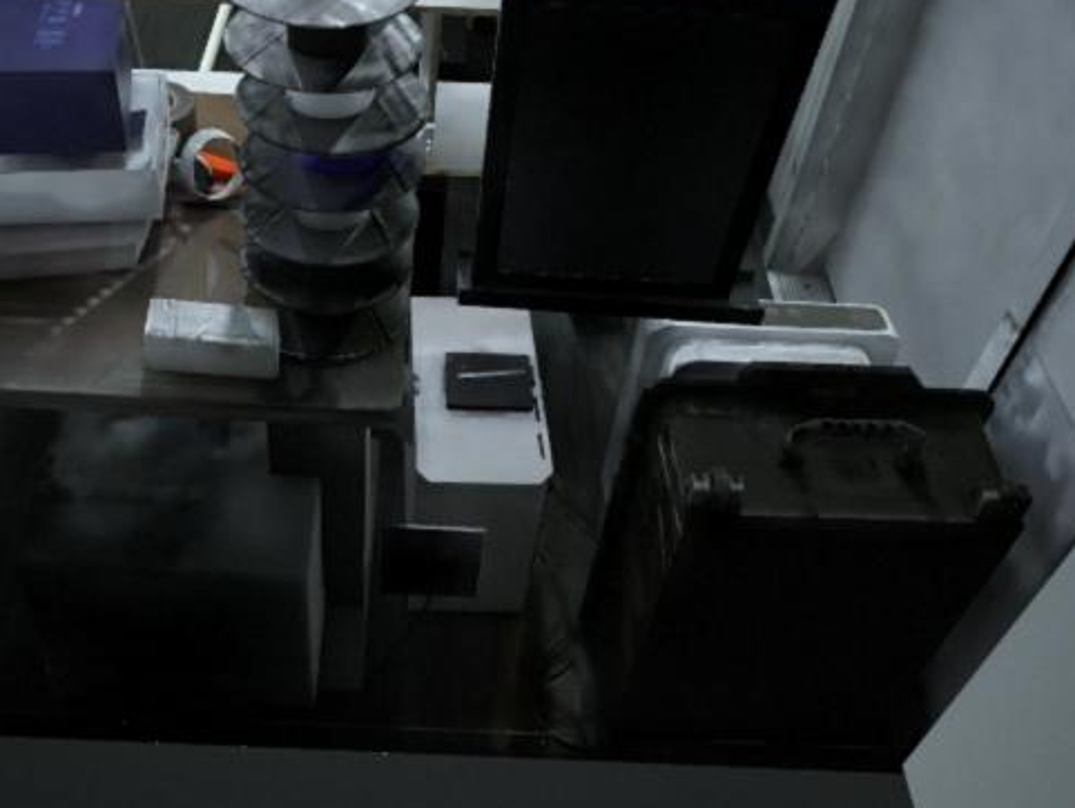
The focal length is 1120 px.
[INFO] object width the hard case at (721, 530) (centimetres): 58
[INFO] measured depth of the filament spool at (384, 164) (centimetres): 123
[INFO] camera range to the hard case at (721, 530) (centimetres): 141
